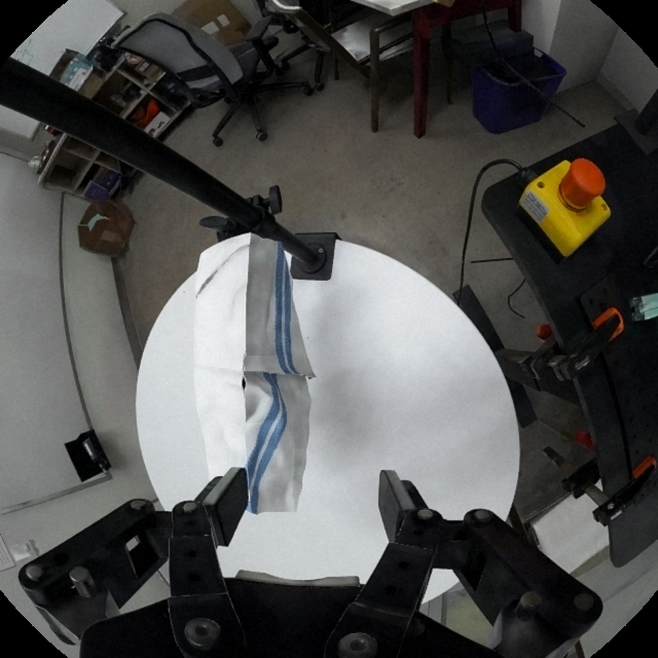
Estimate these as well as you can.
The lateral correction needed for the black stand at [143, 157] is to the left.
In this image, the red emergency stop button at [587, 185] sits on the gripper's right.
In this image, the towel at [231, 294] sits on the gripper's left.
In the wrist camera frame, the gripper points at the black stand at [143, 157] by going up.
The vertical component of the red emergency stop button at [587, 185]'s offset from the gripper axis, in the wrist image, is 193 millimeters up.
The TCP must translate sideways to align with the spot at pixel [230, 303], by 74 millimeters to the left.
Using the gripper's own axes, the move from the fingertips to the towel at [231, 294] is 73 millimeters to the left, 107 millimeters up and 103 millimeters forward.
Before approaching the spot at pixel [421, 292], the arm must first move 151 millimeters to the right and 141 millimeters up.
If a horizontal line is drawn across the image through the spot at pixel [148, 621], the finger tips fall above it.
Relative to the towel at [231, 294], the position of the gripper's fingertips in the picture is lower.
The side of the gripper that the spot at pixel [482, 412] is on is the right.
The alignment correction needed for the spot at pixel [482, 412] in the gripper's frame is 247 millimeters to the right and 47 millimeters down.
